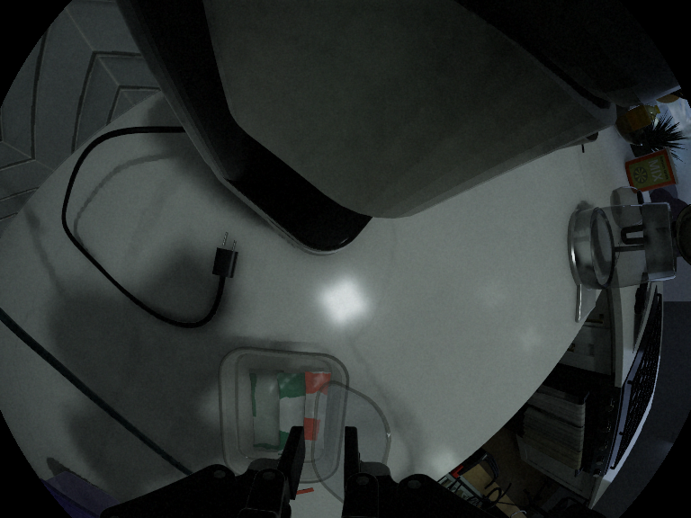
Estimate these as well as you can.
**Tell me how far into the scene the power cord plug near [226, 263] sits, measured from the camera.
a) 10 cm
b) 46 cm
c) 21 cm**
c

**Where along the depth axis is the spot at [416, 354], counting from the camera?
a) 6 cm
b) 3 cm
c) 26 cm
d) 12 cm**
c

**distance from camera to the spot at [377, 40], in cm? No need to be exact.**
2 cm

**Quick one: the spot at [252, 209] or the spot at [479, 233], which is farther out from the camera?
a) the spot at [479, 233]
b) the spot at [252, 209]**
a

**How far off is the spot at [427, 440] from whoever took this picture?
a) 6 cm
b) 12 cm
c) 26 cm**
c

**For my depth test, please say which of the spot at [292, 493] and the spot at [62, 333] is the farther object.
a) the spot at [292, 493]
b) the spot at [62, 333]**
b

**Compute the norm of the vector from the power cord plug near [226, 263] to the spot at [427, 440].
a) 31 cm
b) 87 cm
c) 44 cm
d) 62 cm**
a

